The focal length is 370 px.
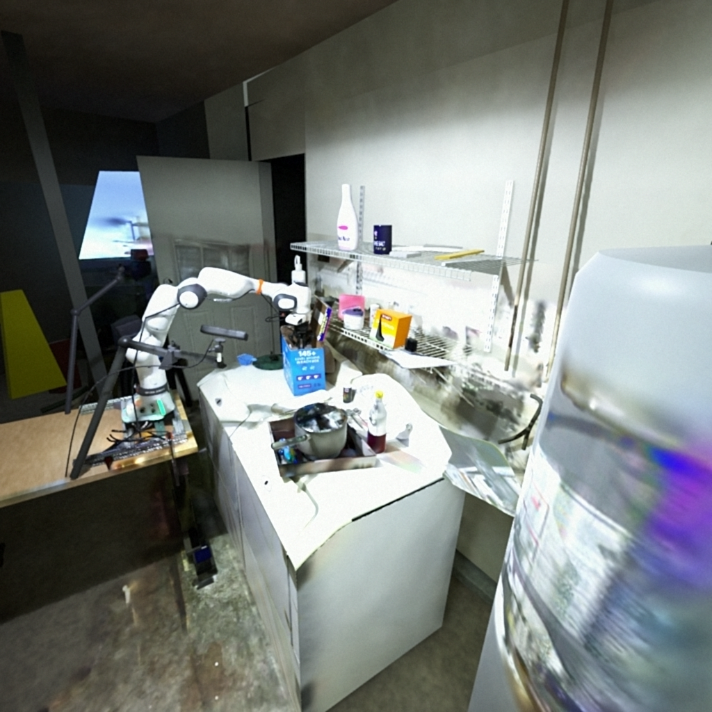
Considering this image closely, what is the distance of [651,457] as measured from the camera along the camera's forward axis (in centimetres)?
59.0

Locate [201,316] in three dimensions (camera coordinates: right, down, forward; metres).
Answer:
(-1.384, -0.351, 3.317)

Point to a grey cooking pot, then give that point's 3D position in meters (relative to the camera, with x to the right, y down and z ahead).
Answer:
(325, 439), at (-0.107, 0.290, 1.284)

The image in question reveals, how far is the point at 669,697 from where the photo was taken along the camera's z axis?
66.5cm

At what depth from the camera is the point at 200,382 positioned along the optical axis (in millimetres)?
2100

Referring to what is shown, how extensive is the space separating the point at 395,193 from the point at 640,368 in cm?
151.7

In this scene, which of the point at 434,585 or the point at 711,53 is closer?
the point at 711,53

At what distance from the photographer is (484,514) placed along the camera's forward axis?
1823 millimetres

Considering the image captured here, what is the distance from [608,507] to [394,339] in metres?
1.01

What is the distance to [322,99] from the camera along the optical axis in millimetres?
2116

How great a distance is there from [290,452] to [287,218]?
8.384 feet

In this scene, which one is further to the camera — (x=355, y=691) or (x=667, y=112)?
(x=355, y=691)

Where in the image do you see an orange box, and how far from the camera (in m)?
[386, 334], 1.605 m

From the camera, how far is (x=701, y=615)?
59.6cm

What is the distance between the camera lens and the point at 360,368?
93.70 inches

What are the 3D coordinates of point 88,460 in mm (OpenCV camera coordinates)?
(-1063, 416, 1475)

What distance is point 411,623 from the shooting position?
1550 mm

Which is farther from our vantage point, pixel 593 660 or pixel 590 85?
pixel 590 85

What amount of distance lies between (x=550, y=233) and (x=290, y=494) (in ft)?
4.19
